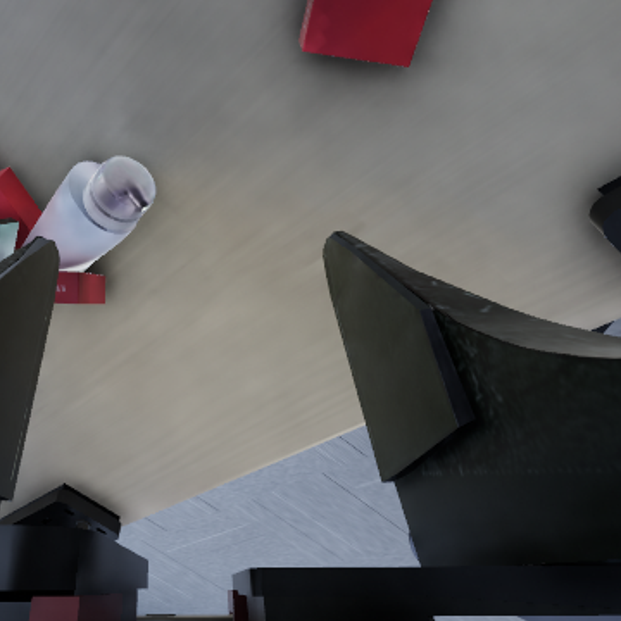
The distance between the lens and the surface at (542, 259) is 270 millimetres.
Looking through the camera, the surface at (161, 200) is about 232 millimetres away.
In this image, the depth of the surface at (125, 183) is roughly 194 millimetres.
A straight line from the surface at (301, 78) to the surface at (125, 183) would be 89 millimetres long.
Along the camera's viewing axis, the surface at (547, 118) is 217 millimetres out.
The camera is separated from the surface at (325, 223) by 248 millimetres.
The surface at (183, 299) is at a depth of 282 millimetres.
